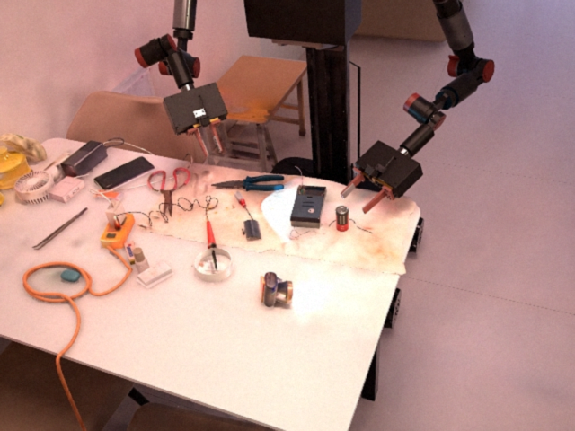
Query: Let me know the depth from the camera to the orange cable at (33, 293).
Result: around 1.30 m
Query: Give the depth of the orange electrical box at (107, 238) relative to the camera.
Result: around 1.40 m
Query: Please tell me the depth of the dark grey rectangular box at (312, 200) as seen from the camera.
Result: around 1.44 m
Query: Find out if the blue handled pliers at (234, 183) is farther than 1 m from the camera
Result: yes
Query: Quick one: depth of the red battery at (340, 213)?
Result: around 1.36 m
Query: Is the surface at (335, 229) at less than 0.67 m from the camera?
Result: no
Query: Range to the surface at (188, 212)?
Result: around 1.49 m
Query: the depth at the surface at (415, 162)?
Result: around 1.35 m
